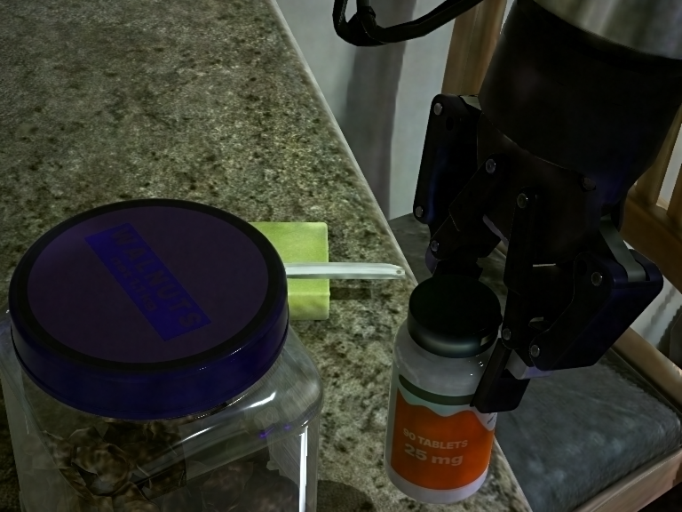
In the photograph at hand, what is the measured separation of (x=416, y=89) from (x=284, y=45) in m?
0.530

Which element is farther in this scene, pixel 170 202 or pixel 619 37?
pixel 170 202

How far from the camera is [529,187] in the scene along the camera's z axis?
0.527 m

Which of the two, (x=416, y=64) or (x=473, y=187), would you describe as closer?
(x=473, y=187)

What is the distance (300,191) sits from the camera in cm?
88.7

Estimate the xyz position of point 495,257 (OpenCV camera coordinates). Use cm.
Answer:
(15.8, 0.1, 136.6)

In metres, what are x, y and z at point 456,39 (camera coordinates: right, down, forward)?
(0.121, -0.225, 1.386)

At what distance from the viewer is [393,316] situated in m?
0.795

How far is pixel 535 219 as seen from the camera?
52.7 centimetres

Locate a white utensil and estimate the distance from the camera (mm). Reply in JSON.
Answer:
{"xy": [354, 271], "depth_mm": 790}

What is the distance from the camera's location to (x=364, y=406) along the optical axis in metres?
0.737

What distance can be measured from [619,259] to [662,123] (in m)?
0.053

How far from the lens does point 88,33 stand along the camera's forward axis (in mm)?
1033

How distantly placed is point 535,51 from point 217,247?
0.163 metres

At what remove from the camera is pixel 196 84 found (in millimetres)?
982

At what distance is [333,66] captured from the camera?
4.884 ft

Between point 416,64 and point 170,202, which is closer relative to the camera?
point 170,202

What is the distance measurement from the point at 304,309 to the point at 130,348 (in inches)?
10.70
